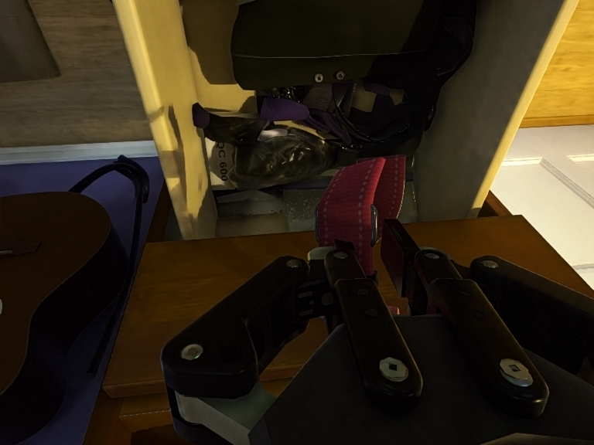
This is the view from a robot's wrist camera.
<question>From the camera's point of view, is the purple leash near (x=283, y=101) or the acoustic guitar near (x=54, y=234) farther away?</question>
<answer>acoustic guitar</answer>
<question>From where the camera is, is pixel (x=522, y=56) the more distant one compared to pixel (x=59, y=103)?</question>
<answer>no</answer>
<question>Let me know the depth of pixel (x=178, y=127). I need it in inches.</question>
<answer>11.3</answer>
